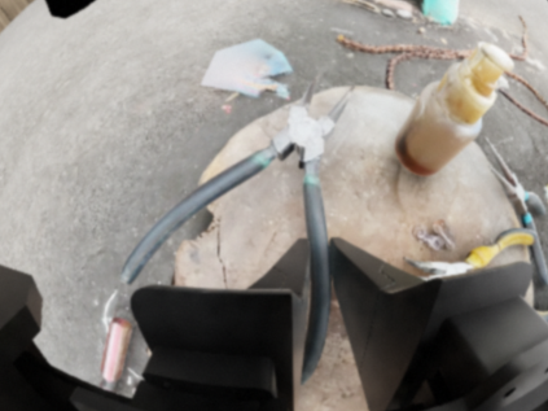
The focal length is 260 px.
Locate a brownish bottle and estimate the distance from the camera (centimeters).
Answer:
(443, 106), 10.4 centimeters

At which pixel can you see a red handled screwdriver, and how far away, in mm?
(118, 326), 165 mm

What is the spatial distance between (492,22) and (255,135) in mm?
687

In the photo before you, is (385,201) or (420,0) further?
(420,0)

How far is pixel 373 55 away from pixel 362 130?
0.21 m

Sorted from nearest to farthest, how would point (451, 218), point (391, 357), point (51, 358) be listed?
point (391, 357)
point (451, 218)
point (51, 358)

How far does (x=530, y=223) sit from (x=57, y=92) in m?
0.70

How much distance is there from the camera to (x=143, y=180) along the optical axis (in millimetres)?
219

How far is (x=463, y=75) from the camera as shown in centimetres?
8.6

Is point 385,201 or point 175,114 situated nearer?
point 385,201

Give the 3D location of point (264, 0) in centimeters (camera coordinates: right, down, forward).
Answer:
(-2.1, -34.6, 34.2)

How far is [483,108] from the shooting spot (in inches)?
3.43

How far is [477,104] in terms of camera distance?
8.6 cm

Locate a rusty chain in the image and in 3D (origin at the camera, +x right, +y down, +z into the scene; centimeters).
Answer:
(425, 55), at (22.0, -22.0, 28.6)

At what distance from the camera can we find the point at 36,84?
371 mm

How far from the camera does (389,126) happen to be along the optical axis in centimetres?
16.9

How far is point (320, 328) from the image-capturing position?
94mm

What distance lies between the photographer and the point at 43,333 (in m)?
0.19

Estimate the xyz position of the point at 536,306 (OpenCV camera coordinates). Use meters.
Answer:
(0.259, 0.105, 0.146)

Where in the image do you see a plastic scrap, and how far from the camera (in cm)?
(267,61), 25.6 cm

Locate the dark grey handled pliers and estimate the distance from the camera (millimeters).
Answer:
(288,141), 123 millimeters

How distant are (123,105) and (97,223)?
0.14 meters
